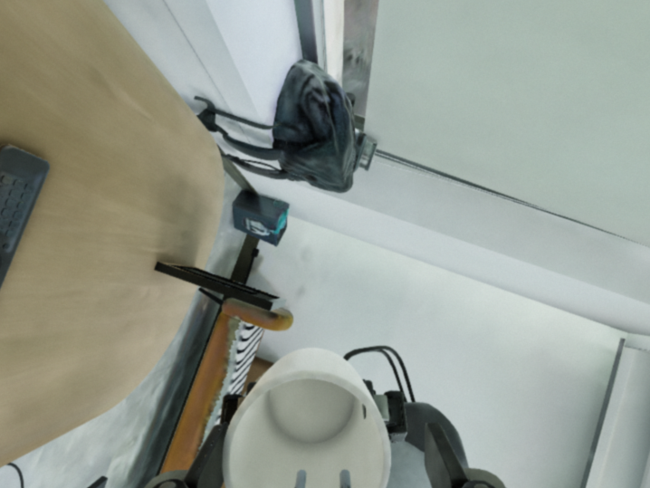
Prompt: The dark blue box located at column 263, row 215 vs the black backpack located at column 310, row 136, which is nearer the lens?
Response: The closer one is the black backpack.

Prompt: Could you tell me how far apart the black backpack located at column 310, row 136 and the spot at column 253, row 473 really are?
Response: Roughly 0.918 metres.

Prompt: How far is the spot at column 35, row 338 from me, looking through this camera?
Response: About 0.396 metres.

Prompt: Would you say the spot at column 310, row 170 is behind the spot at column 253, row 473, depth-wise, from the camera's view?
Response: Yes.

Prompt: In three-dimensional space, how far apart are the spot at column 35, row 338 and the dark blue box located at column 263, row 215?
Response: The distance is about 1.677 metres.

